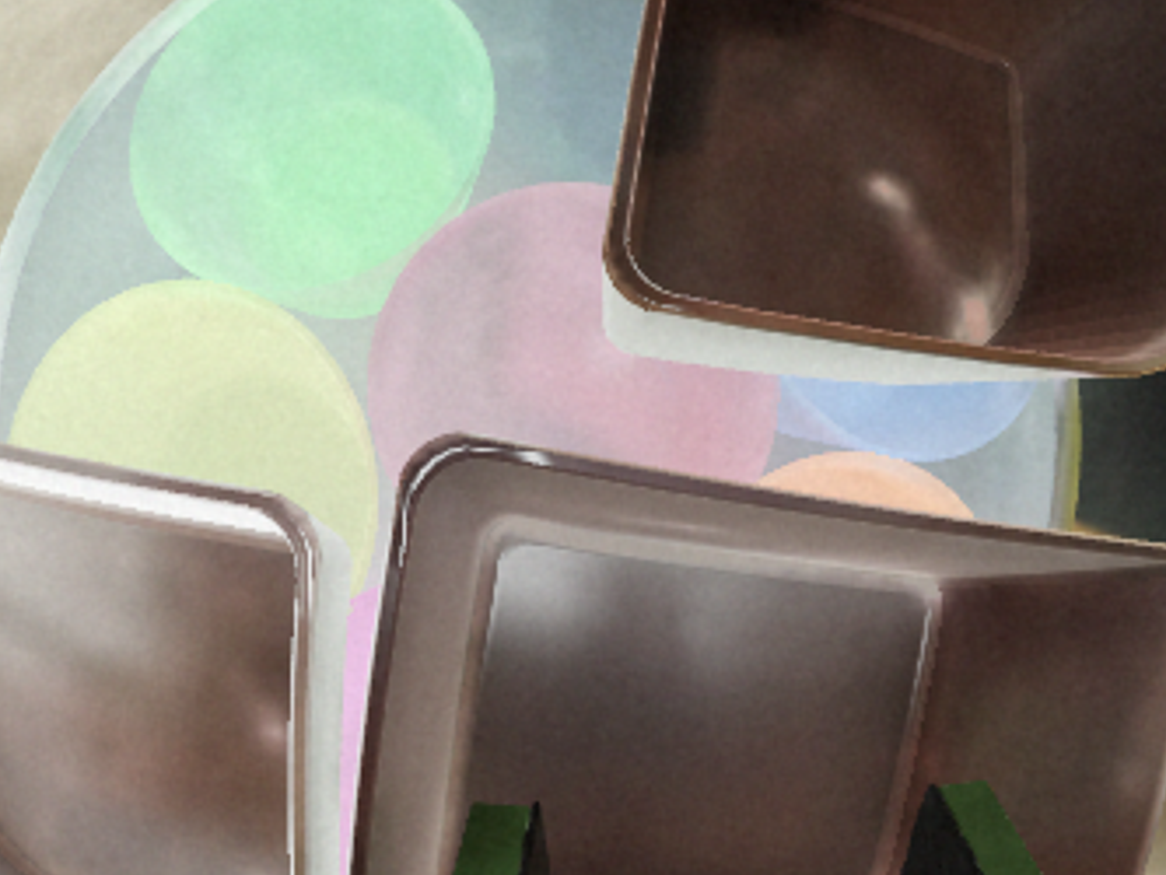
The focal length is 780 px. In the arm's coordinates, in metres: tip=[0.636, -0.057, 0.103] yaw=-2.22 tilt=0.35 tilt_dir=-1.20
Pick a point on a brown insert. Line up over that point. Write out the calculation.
Brown insert: at (796, 169)
Where the gripper would land: (680, 779)
Error right in the picture ≈ 0.023 m
Error up in the picture ≈ 0.109 m
Picture right, in the arm's axes = (cos(yaw), sin(yaw)) = (cos(-2.22), sin(-2.22)) = (-0.605, -0.797)
Picture up, in the arm's axes = (-sin(yaw), cos(yaw)) = (0.797, -0.605)
Move = error right * picture right + error up * picture up = 0.023 * (-0.605, -0.797) + 0.109 * (0.797, -0.605) = (0.073, -0.084) m
New position = tip + move = (0.636, -0.057) + (0.073, -0.084) = (0.709, -0.141) m
Length of the move = sqrt(0.073^2 + (-0.084)^2) = 0.111 m
Lined up before the move (within 0.02 m)? 0.111 >= 0.02, so no
